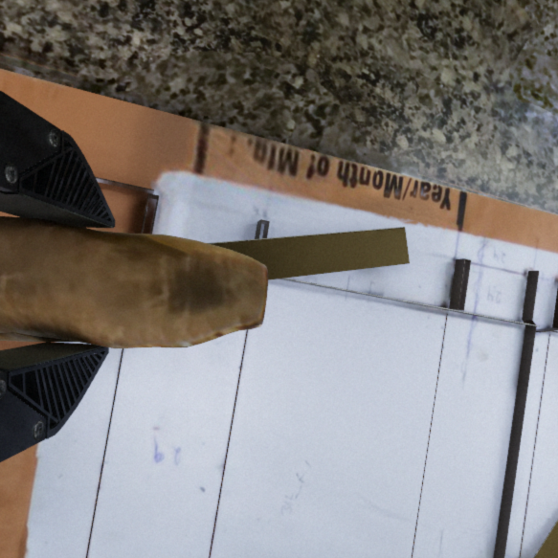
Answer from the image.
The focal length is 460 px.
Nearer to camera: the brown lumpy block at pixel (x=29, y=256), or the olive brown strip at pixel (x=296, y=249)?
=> the brown lumpy block
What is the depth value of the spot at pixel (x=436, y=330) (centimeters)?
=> 30.7cm
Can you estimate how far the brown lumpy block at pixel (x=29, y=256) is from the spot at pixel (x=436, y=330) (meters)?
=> 0.244m
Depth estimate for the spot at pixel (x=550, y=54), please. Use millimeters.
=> 357mm
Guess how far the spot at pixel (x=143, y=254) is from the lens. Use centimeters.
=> 18.0cm
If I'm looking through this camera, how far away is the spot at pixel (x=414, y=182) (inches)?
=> 12.0in
